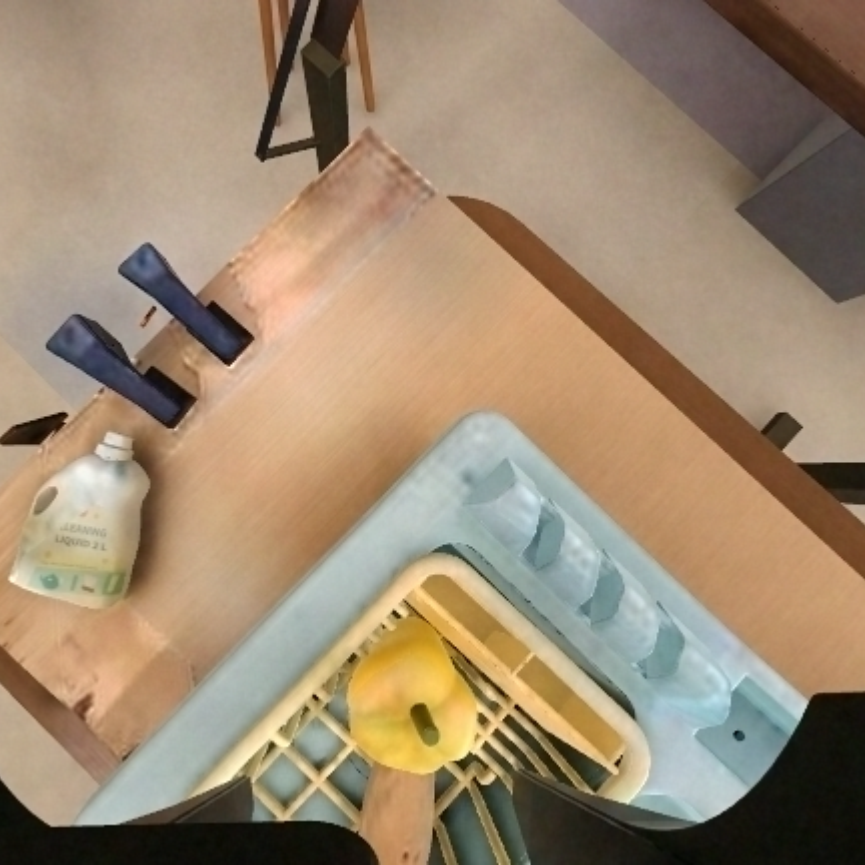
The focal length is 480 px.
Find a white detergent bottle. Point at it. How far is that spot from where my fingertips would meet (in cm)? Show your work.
Where the fingertips would meet: pixel (382, 785), depth ≈ 13.5 cm
White detergent bottle: pixel (77, 529), depth ≈ 26.4 cm
Ahead = object depth - fingertip depth = 26.4 - 13.5 = 12.9 cm
Right of the fingertips ≈ -16.2 cm
Down from the fingertips ≈ -4.6 cm
Total distance = √(ahead² + right² + down²) = √(12.9² + (-16.2)² + (-4.6)²) = 21.2 cm
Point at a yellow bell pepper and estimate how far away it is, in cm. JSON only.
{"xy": [419, 727], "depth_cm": 17.0}
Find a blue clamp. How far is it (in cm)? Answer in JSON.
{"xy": [95, 343], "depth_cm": 25.4}
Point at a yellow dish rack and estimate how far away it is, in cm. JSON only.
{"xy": [549, 679], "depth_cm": 24.0}
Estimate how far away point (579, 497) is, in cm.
21.2
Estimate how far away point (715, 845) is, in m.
0.059
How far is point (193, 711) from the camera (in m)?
0.205
